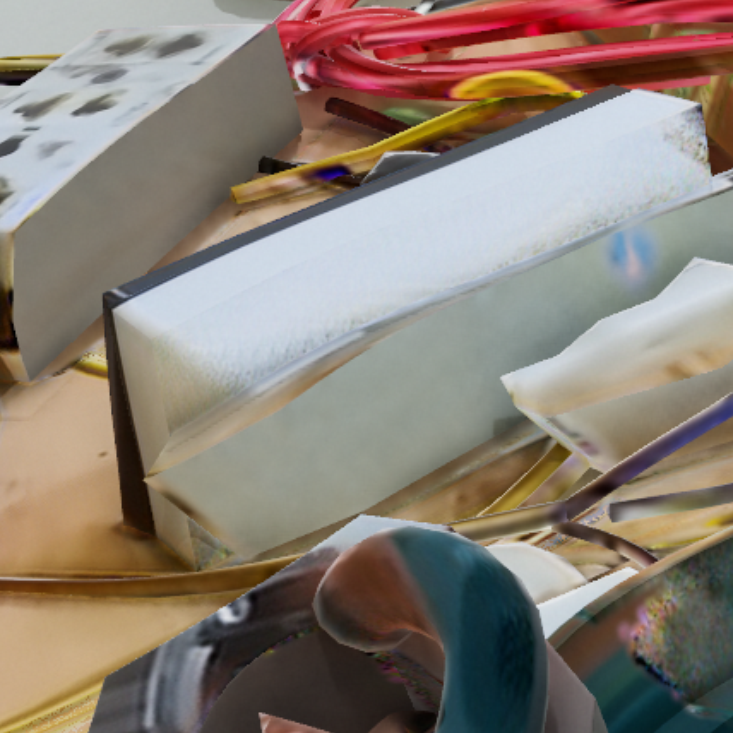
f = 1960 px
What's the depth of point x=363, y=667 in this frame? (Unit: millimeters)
Roughly 252 millimetres
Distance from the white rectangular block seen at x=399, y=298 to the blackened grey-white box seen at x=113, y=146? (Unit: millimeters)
Roughly 101 millimetres
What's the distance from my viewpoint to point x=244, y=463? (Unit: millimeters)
Roughly 320 millimetres
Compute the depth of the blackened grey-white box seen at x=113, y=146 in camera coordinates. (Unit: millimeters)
Roughly 409 millimetres
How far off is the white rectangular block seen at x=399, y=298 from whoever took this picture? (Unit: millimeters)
Roughly 334 millimetres
